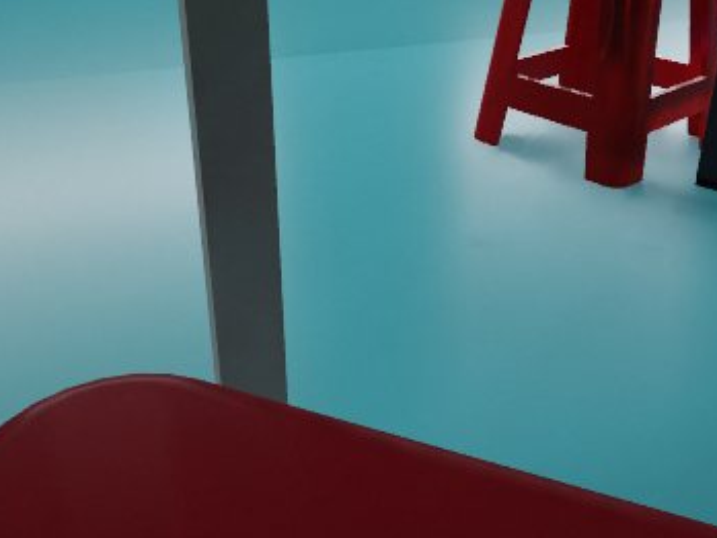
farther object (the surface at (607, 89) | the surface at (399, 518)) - the surface at (607, 89)
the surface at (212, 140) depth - 0.6 meters
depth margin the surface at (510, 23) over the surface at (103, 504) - 1.3 meters
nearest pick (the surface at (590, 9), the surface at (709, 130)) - the surface at (709, 130)
